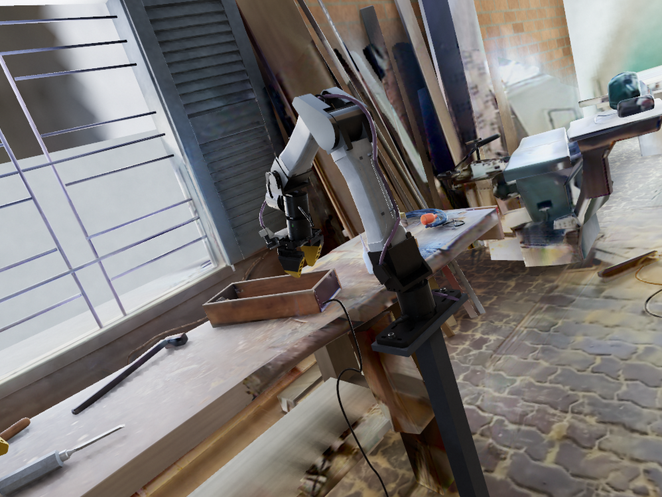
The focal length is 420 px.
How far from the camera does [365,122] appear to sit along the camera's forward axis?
29.12 inches

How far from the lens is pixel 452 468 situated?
87.2 centimetres

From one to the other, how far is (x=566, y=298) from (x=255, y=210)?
5.102ft

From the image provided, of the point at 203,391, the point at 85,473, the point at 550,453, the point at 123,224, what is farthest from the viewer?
the point at 123,224

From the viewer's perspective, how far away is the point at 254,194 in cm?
195.6

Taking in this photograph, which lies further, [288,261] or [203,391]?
[288,261]

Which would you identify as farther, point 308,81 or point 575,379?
point 308,81

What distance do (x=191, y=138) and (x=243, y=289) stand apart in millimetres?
870

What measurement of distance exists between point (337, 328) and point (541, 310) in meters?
1.479

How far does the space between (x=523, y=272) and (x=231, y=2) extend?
81.22 inches

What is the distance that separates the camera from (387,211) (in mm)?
751

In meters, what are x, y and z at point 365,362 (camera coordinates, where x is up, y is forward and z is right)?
(-0.288, 1.073, 0.088)

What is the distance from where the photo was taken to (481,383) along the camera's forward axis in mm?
1682

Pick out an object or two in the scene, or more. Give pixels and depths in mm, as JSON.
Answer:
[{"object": "hammer", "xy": [111, 383], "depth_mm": 976}, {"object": "open wooden box", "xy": [241, 306], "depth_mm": 1086}, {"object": "blue cable coil", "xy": [425, 221], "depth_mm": 1380}, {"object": "chisel", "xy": [27, 476], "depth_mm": 694}]

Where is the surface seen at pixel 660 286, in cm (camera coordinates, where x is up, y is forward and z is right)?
(-16.9, 190.8, 147.8)

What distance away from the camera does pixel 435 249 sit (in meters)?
1.197

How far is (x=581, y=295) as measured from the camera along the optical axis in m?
2.047

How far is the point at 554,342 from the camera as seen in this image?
178.2 cm
